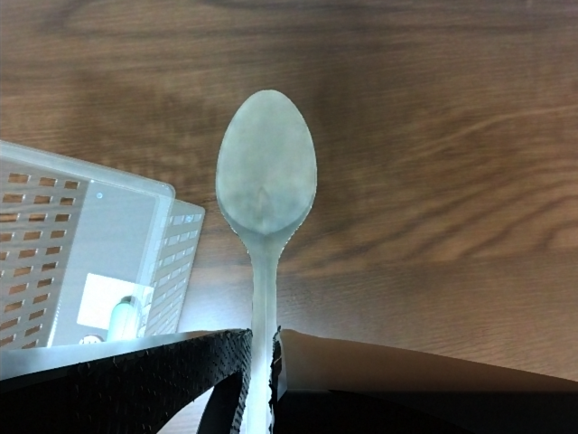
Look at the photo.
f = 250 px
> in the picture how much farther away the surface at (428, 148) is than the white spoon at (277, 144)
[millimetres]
132 mm.
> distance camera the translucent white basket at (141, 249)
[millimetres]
215 mm.
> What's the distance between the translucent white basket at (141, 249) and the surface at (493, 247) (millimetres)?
309 mm.
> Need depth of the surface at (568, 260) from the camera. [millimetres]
216 mm.
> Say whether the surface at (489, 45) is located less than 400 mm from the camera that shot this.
Yep.
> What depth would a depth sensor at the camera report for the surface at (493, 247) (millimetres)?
216 mm.
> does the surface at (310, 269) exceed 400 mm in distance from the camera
Nope.
